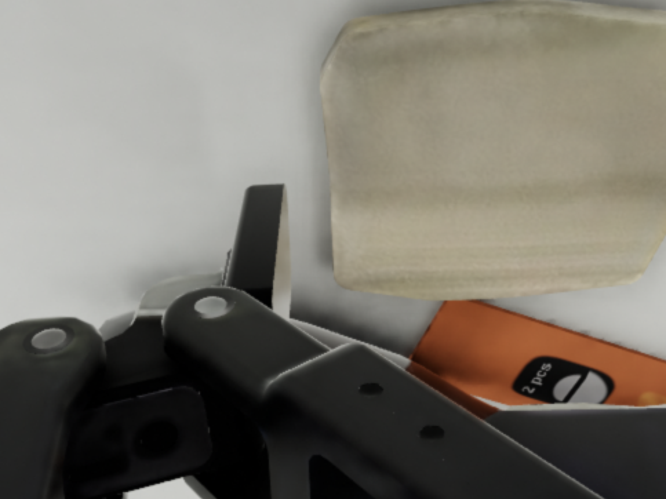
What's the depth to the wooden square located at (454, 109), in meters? 0.167 m
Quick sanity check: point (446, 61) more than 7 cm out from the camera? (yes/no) yes
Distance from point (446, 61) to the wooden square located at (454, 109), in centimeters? 1.0 cm
